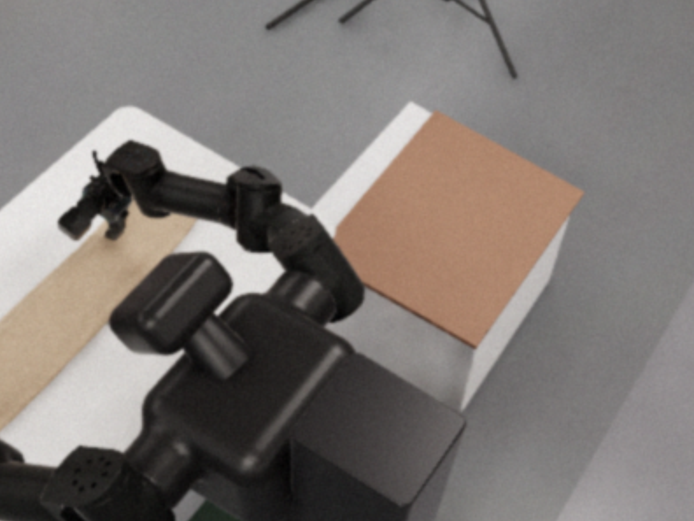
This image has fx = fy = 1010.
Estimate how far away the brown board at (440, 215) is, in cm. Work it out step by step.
True span ≈ 50.0 cm
Opposite edges: (380, 173), (527, 276)
Apparent span = √((527 - 380)² + (276 - 173)²) = 179 px
Depth = focal length · true span / apparent span = 1010 · 50.0 / 179 = 282.1 cm
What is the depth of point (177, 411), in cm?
133.6
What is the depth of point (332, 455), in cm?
125.0
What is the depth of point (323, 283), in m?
1.507
